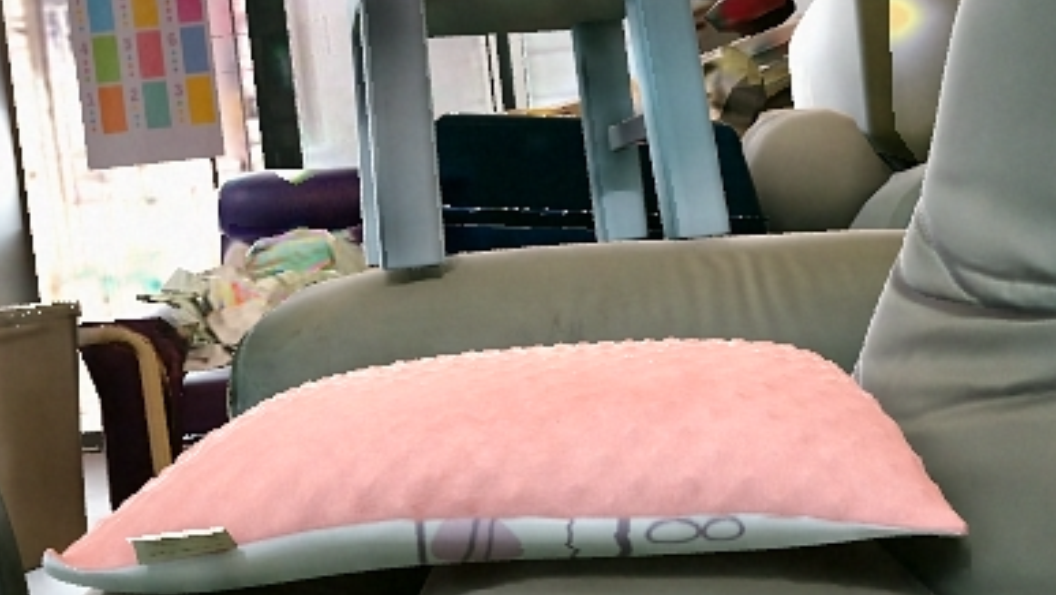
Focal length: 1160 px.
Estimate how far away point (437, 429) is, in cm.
58.2
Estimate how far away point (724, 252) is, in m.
1.018
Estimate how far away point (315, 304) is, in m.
1.011
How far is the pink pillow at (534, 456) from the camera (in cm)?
59.3
